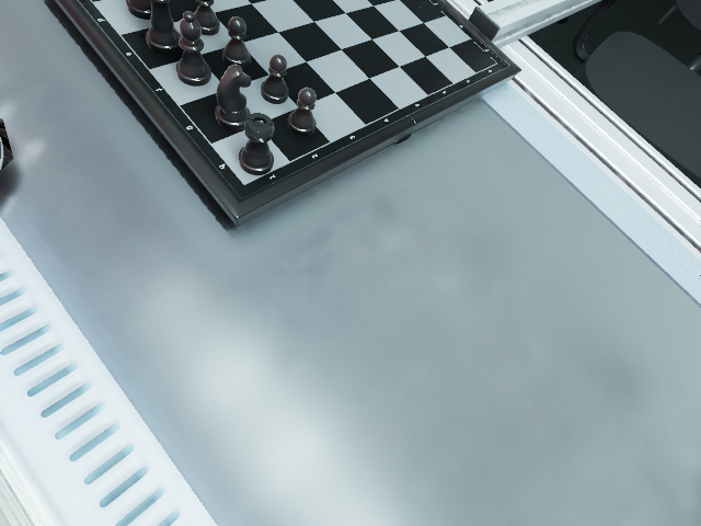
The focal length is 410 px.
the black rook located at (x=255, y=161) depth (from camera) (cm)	22.1
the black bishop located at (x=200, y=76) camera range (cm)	24.1
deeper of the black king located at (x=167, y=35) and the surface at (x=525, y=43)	surface at (x=525, y=43)
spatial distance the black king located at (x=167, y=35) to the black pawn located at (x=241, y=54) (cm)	4.3
